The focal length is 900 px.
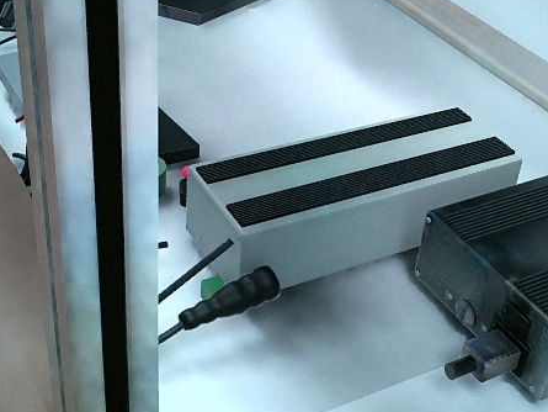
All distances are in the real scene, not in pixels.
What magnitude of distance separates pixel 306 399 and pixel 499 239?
0.15 metres

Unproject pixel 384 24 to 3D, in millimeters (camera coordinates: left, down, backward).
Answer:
(-119, -195, -963)

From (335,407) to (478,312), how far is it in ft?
0.36

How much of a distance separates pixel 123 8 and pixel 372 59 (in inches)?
24.11

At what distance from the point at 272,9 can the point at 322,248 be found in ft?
1.49

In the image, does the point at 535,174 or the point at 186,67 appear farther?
the point at 186,67

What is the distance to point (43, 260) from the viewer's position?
381 mm

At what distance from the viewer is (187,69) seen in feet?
2.77

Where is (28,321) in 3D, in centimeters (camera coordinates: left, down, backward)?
(14.4, 6.8, -54.1)

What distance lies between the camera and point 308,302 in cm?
59.5

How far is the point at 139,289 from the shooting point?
377mm

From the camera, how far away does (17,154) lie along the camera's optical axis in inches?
27.24

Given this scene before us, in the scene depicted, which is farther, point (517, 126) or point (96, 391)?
point (517, 126)

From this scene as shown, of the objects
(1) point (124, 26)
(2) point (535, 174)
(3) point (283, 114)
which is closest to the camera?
(1) point (124, 26)

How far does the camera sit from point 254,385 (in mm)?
533

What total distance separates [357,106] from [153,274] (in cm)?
46.8

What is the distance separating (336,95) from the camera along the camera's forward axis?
0.83 m

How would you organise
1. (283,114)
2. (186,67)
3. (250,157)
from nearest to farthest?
(250,157) → (283,114) → (186,67)

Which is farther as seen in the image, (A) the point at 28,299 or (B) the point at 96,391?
(A) the point at 28,299

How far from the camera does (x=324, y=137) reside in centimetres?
64.5

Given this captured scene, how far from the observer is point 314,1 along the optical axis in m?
1.00

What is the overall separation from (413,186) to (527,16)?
0.49 metres

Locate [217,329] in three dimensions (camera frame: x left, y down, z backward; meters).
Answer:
(0.035, 0.077, -0.568)
